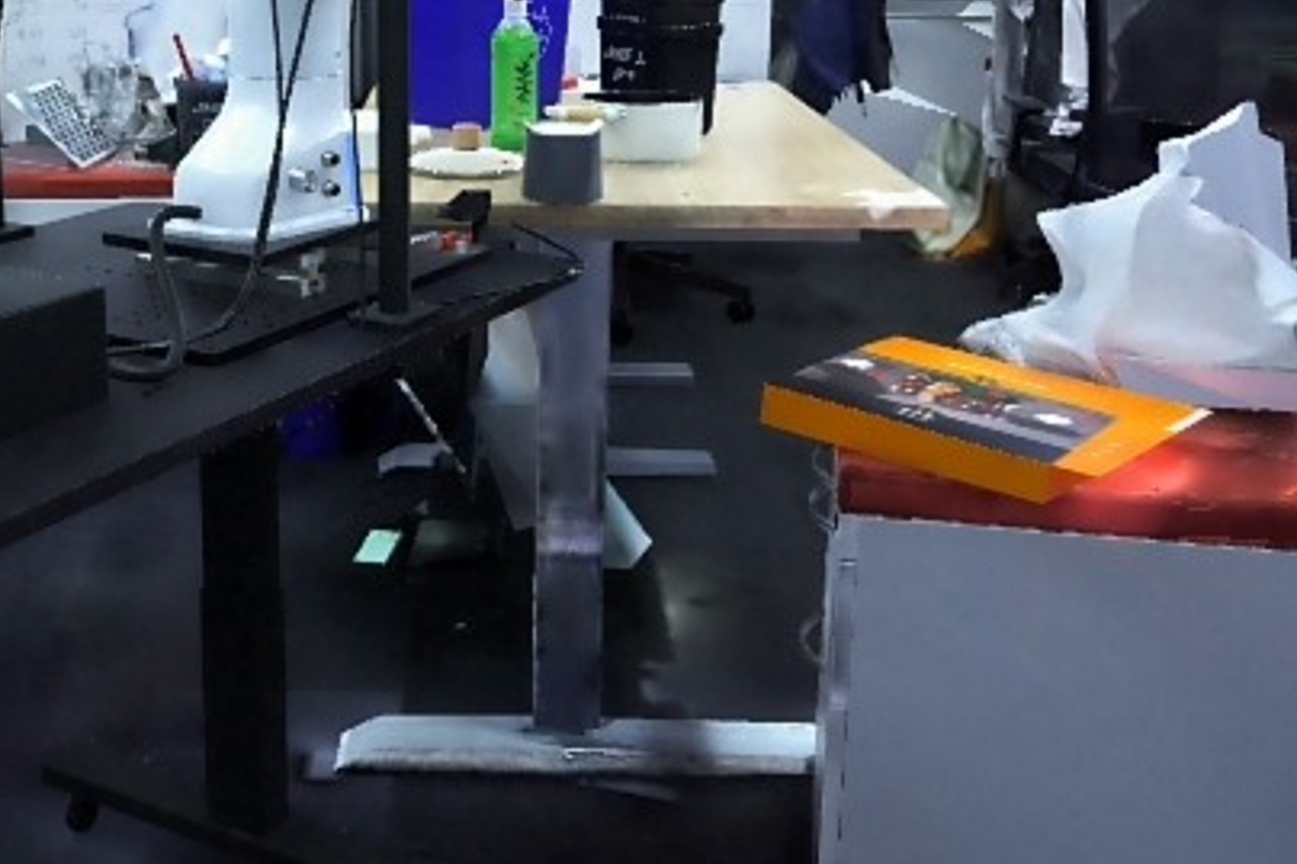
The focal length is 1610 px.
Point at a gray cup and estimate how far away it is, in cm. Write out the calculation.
Pixel: (576, 175)
Edge pixels: (524, 167), (602, 167)
Size in pixels = 602 − 524 = 78 px
Actual size ≈ 9.0 cm
Distance from the camera = focal length × actual size ÷ size in pixels = 1610 × 9.0 ÷ 78 = 185.8 cm
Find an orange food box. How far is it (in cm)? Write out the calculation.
Pixel: (887, 403)
Edge pixels: (786, 375), (1133, 458)
Size in pixels = √((1133 − 786)² + (458 − 375)²) = 357 px
Actual size ≈ 35.0 cm
Distance from the camera = focal length × actual size ÷ size in pixels = 1610 × 35.0 ÷ 357 = 157.8 cm
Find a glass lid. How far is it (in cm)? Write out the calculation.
Pixel: (457, 165)
Edge pixels: (421, 150), (512, 150)
Size in pixels = 512 − 421 = 91 px
Actual size ≈ 11.7 cm
Distance from the camera = focal length × actual size ÷ size in pixels = 1610 × 11.7 ÷ 91 = 207.0 cm
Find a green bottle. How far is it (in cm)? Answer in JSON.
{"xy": [512, 30], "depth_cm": 216.6}
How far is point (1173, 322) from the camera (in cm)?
161.3
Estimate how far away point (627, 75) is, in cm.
231.2
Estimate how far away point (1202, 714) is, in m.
1.518
